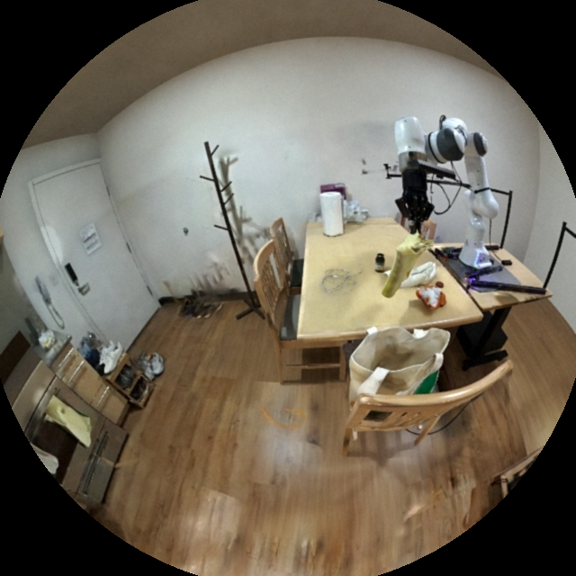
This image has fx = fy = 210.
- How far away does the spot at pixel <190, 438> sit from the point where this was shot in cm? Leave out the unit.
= 103
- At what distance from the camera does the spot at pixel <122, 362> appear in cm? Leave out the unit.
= 114
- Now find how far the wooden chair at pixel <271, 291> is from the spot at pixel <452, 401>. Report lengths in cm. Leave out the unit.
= 102
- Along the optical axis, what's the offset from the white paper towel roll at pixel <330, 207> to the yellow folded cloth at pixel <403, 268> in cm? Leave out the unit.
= -74
